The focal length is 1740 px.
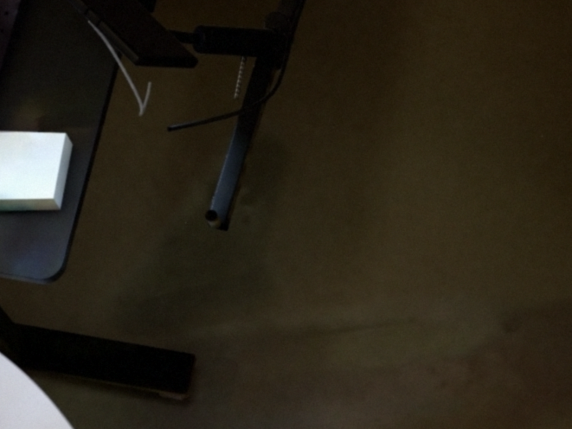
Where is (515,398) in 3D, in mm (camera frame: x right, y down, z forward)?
(373, 299, 2835)

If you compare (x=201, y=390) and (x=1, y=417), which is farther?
(x=201, y=390)

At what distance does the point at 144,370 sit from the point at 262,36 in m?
1.146

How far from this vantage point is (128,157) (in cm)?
303.8

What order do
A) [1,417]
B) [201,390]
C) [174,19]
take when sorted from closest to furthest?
[1,417]
[201,390]
[174,19]

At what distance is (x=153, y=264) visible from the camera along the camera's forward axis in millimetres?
2966

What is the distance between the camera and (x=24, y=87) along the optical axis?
2.155 m

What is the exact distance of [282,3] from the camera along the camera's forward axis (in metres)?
1.862

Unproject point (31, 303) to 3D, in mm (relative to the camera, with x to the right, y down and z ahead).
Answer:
(-433, 151, 2960)

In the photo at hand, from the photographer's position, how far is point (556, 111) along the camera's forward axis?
300.2 cm

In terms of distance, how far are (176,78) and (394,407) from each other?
71.0cm

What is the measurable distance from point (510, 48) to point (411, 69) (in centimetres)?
17.8

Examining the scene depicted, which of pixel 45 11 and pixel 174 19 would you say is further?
pixel 174 19

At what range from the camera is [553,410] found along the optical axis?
2.824 metres

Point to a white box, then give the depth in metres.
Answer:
[28, 157], 2.077 metres

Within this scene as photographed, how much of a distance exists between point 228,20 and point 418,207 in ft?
1.620

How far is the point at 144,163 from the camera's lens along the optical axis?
3031mm

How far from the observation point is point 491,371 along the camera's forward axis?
2854 millimetres
